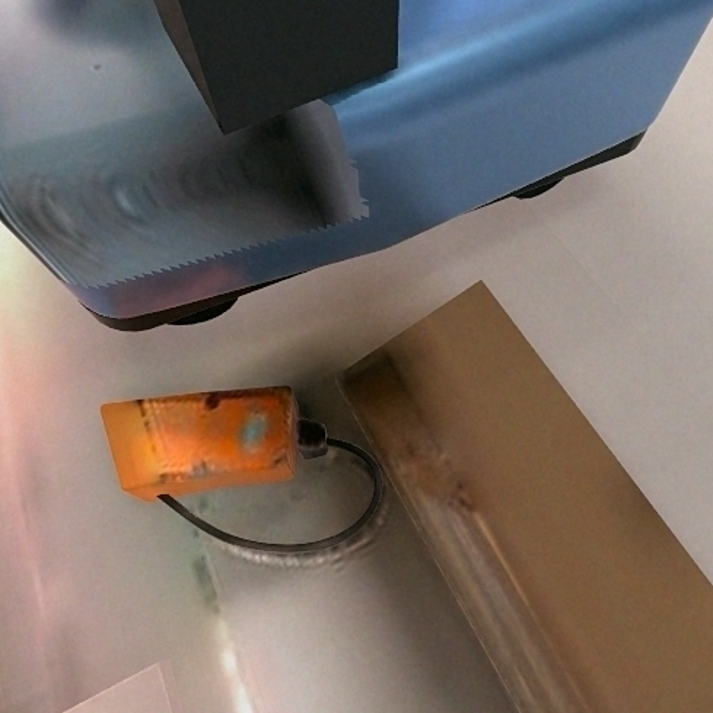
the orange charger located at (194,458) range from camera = 53cm
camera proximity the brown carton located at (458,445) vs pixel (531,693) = pixel (531,693)
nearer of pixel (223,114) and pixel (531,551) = pixel (223,114)
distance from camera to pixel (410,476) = 56cm
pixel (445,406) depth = 59cm
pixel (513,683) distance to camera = 48cm
